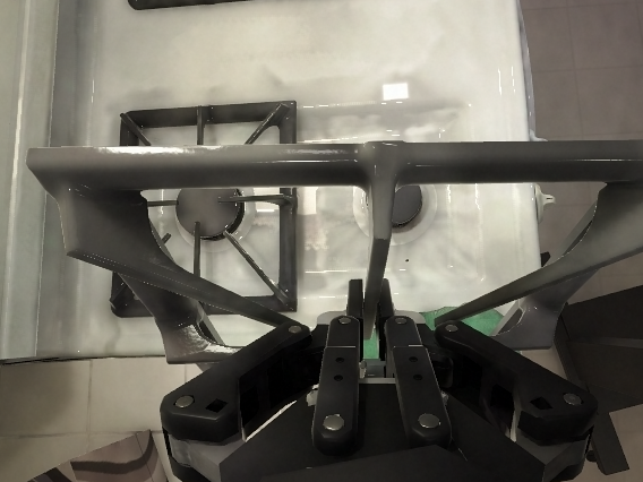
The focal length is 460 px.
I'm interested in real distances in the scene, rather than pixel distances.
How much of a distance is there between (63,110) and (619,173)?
0.62 m

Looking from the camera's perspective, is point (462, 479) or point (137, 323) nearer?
point (462, 479)

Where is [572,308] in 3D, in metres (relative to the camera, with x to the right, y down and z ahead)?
(0.709, 0.191, 1.244)

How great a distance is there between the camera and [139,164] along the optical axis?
151 millimetres

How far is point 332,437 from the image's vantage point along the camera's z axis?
0.377 ft

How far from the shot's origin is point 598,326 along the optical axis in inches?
48.24

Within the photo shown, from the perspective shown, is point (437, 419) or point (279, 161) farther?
point (279, 161)

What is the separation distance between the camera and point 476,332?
0.533 ft

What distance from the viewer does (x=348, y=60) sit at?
0.58 meters

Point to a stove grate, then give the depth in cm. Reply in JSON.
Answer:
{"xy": [637, 211], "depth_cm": 15.8}

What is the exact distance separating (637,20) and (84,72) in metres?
1.69

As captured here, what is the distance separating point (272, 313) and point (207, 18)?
0.54 meters

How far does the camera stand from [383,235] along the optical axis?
147 millimetres

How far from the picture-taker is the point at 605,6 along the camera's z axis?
4.908 feet

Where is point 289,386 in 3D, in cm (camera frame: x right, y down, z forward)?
(-1.2, 5.5, 17.3)

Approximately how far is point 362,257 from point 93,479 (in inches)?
13.70

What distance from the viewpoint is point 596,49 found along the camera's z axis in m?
1.47
